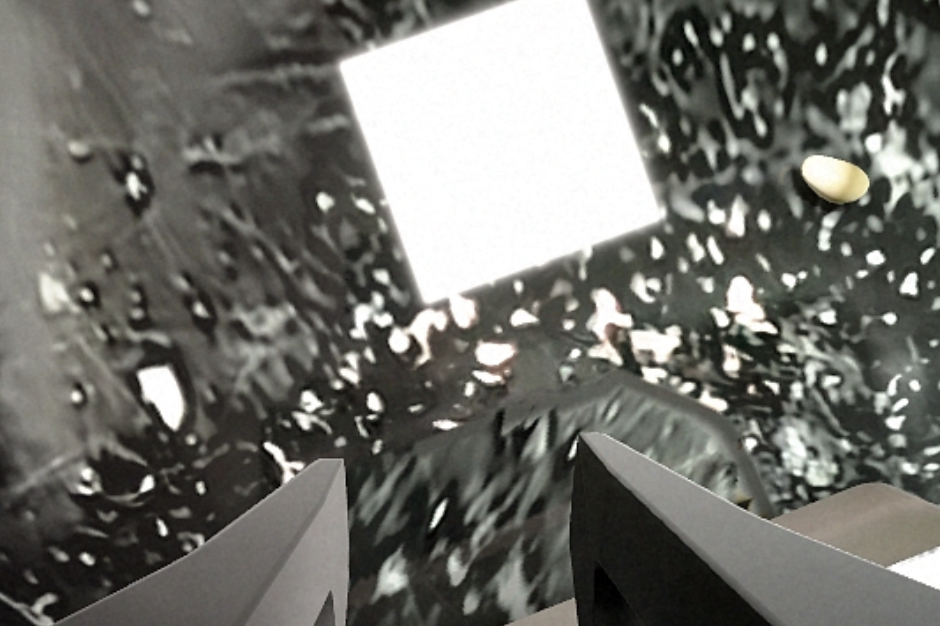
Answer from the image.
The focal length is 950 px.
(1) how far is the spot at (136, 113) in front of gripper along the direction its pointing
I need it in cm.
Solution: 8.9cm.
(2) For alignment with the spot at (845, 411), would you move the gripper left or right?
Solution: Right.
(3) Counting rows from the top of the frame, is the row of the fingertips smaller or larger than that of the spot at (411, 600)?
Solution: Smaller.
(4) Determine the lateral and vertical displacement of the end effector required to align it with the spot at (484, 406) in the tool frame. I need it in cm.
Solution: 0.7cm right and 2.9cm down.
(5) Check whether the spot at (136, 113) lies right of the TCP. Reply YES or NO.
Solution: NO.
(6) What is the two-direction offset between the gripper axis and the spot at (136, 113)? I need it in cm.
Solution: 5.7cm left and 2.1cm up.
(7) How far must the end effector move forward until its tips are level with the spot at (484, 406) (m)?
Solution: 0.069m.
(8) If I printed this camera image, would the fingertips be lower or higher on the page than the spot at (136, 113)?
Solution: Lower.
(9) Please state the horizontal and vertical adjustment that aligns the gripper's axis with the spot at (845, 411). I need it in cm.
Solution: 7.6cm right and 3.1cm down.
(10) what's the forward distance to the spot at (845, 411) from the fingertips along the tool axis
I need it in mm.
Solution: 71mm.
